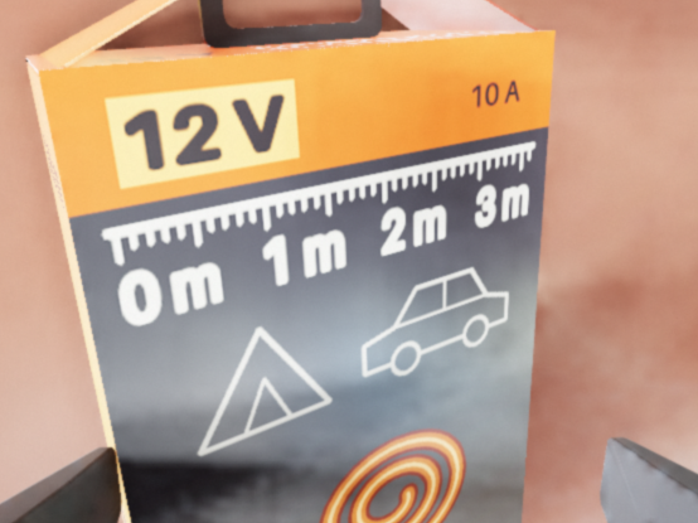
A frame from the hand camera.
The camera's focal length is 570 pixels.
the extension cord box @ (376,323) sideways correction - 0.4 centimeters right
forward fingertip travel left to the extension cord box - 2.3 centimeters
fingertips → pixel (636,1) - 19.9 centimeters
the extension cord box above/below tool axis (wrist cam) - 1.8 centimeters up
